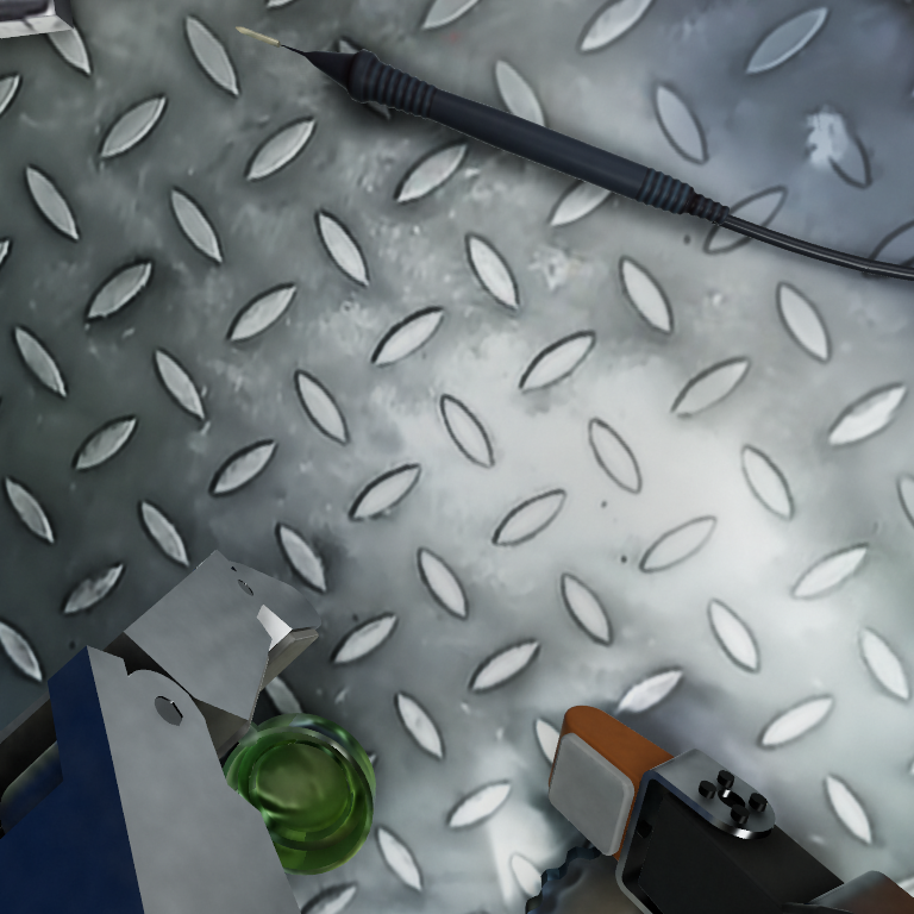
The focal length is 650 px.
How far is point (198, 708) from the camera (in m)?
0.097
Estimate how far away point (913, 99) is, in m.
0.181
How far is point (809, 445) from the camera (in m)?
0.195
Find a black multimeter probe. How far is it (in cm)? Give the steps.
Pixel: (642, 187)
Opposite edges: (244, 27), (720, 223)
Size in pixels = sqrt((720 - 244)^2 + (223 - 27)^2) = 515 px
Real size ≈ 14.5 cm
Distance from the camera = focal length * real size / size in pixels = 650 * 14.5 / 515 = 18.3 cm
